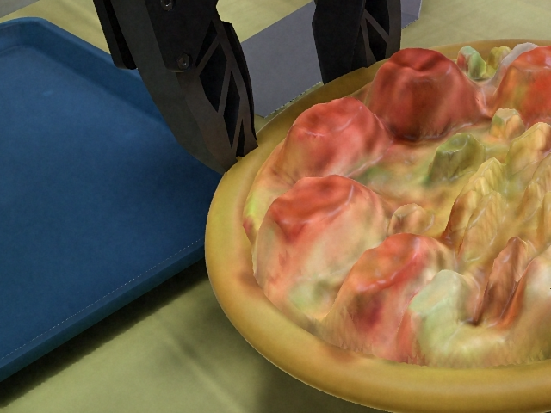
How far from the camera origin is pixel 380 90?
0.340 meters

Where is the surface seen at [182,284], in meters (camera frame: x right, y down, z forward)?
(-0.040, 0.034, 0.436)

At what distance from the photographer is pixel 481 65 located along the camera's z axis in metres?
0.352

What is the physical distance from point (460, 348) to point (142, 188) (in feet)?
0.875

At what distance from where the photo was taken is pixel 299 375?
26.9 cm

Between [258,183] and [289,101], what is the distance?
218mm

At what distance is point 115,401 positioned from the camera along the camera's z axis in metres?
0.385

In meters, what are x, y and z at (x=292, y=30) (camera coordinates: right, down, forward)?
(0.010, -0.108, 0.613)

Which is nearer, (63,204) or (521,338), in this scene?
(521,338)

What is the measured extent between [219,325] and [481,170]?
0.154 metres

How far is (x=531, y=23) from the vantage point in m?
0.576

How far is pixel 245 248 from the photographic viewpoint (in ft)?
1.023

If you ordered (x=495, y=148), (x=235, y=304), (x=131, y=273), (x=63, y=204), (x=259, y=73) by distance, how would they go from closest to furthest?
1. (x=235, y=304)
2. (x=495, y=148)
3. (x=131, y=273)
4. (x=63, y=204)
5. (x=259, y=73)

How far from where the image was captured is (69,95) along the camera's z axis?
0.587 meters

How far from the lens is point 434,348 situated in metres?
0.260

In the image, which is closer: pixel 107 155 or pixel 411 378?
pixel 411 378

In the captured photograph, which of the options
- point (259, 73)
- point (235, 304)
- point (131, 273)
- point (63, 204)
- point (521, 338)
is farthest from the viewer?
point (259, 73)

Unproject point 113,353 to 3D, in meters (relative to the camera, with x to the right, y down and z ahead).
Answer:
(-0.066, 0.060, 0.407)

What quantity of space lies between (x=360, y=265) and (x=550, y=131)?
0.085 meters

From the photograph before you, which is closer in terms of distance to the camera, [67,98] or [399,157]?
[399,157]

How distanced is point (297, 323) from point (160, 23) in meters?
0.101

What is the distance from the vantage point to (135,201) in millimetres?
487

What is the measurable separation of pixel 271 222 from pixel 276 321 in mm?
30
